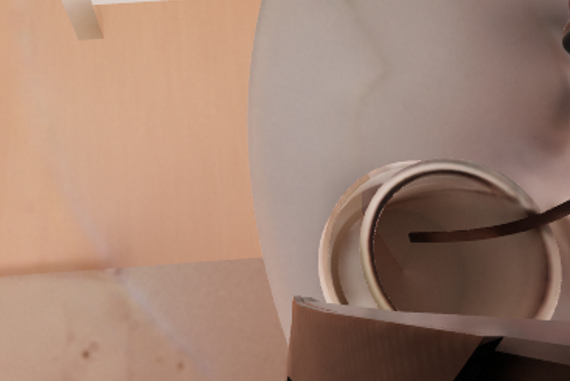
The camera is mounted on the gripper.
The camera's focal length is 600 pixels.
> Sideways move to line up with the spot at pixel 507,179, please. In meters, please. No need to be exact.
0.14 m to the right
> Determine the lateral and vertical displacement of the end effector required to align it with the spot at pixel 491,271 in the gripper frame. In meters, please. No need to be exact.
0.15 m to the right, 0.07 m down
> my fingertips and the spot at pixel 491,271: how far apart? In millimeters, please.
approximately 268 mm
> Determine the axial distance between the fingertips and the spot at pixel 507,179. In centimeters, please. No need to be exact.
approximately 18 cm
